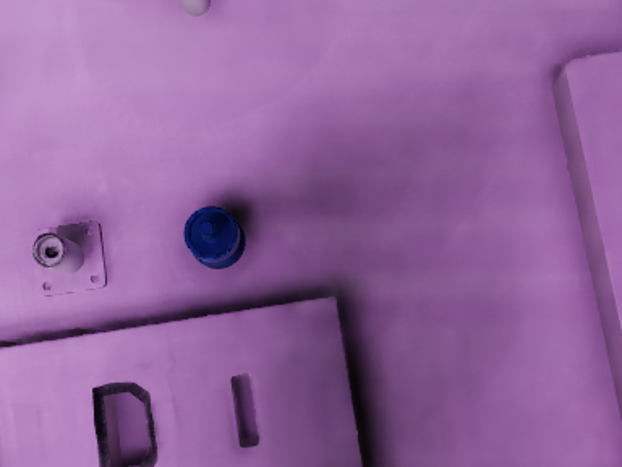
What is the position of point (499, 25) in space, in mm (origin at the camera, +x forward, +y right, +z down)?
(225, 50, -56)

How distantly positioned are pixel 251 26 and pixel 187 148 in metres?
0.038

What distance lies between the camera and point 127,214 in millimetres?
220

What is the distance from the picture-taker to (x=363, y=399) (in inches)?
8.28

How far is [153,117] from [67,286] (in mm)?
49

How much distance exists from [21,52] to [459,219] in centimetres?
12.5

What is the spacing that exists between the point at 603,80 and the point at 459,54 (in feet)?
0.124

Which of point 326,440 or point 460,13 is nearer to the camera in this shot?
point 326,440

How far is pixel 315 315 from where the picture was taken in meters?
0.205

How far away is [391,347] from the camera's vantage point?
0.212 m

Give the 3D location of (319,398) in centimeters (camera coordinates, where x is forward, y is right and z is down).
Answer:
(20.2, 0.2, 3.9)

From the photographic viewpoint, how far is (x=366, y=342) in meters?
0.213

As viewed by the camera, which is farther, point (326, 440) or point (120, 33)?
point (120, 33)

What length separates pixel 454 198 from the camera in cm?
21.8

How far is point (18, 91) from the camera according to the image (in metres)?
0.226

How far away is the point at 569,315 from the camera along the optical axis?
0.697 feet

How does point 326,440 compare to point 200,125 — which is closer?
point 326,440
